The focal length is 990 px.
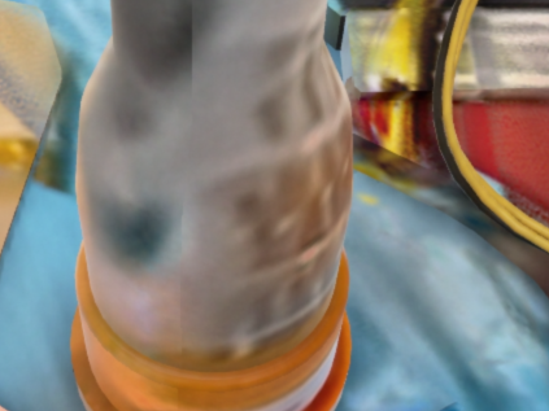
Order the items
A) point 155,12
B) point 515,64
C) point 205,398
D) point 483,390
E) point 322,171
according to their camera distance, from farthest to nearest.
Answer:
point 515,64
point 483,390
point 205,398
point 322,171
point 155,12

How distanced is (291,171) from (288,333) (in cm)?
3.9

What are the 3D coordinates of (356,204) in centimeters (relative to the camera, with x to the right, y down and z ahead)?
(1.9, 0.0, 23.6)

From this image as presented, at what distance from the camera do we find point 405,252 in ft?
0.749

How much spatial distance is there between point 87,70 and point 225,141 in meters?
0.136

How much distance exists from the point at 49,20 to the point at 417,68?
100mm

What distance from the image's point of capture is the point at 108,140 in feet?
0.453

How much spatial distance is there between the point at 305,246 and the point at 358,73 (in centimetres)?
10.1

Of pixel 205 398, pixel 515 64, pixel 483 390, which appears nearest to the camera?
pixel 205 398

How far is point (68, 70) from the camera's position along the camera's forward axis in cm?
25.7

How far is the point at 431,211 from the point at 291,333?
80 mm

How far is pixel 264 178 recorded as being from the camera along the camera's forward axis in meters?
0.135

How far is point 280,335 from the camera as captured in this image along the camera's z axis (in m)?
0.164

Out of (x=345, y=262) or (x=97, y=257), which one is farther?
(x=345, y=262)

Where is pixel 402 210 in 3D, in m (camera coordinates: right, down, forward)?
(0.030, 0.001, 0.235)

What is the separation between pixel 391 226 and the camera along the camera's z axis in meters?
0.232

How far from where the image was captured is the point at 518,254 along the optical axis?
0.736ft

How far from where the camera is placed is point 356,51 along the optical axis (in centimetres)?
24.6

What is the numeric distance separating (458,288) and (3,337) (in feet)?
0.328

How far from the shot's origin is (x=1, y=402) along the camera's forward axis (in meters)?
0.199

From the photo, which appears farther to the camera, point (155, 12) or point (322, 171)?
point (322, 171)

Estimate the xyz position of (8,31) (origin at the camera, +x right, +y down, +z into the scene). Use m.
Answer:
(-0.070, -0.046, 0.261)
